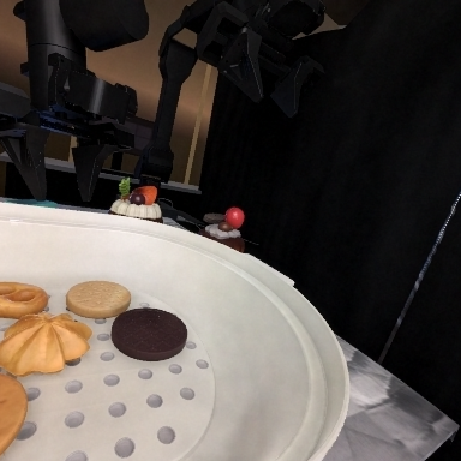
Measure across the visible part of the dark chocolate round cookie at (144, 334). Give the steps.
Real span ~ 4.4 cm
Edge pixels: (110, 334), (187, 334)
Span in the image = 187 - 110 = 77 px
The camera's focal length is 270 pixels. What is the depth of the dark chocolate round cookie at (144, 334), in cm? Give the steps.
Depth = focal length * real span / span in the image = 270 * 4.4 / 77 = 15.4 cm
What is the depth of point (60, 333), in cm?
13.0
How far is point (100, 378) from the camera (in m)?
0.12
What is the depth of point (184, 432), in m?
0.11
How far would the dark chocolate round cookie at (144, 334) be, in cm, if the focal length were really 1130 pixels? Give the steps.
Depth = focal length * real span / span in the image = 1130 * 4.4 / 77 = 64.6 cm
